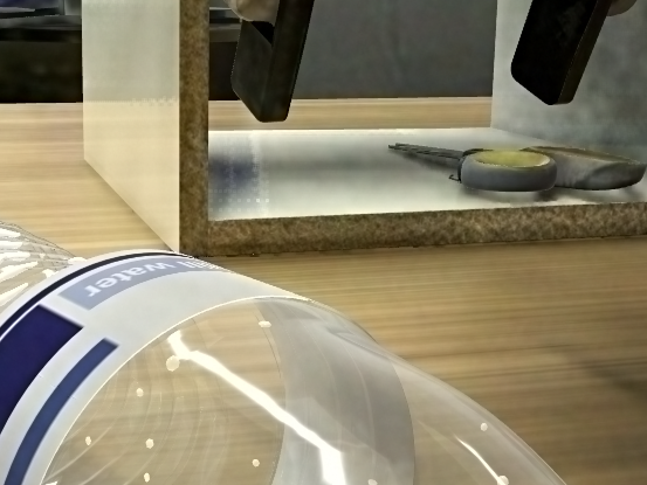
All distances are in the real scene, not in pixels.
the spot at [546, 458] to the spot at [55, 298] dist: 153 millimeters.
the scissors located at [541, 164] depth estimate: 525 millimeters.
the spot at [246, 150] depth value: 674 millimeters.
